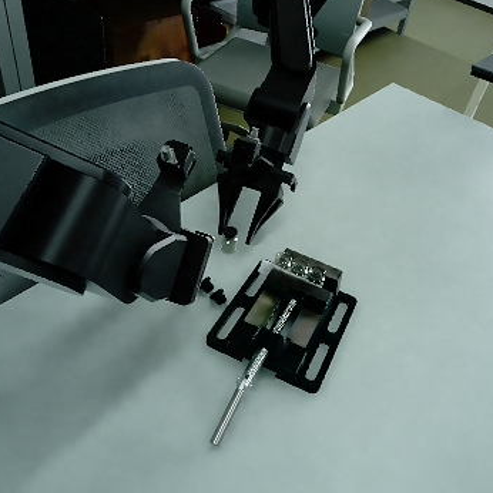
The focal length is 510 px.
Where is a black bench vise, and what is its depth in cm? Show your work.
Position in the image: (248, 338)
Opposite edges: (211, 328), (324, 378)
Size in pixels = sqrt((324 - 211)^2 + (378 - 328)^2) = 124 px
Real size: about 13.7 cm
Depth = focal length * real size / size in pixels = 510 * 13.7 / 124 = 56.3 cm
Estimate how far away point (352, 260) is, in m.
0.713
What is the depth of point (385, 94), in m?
1.142
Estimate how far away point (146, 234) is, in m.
0.373
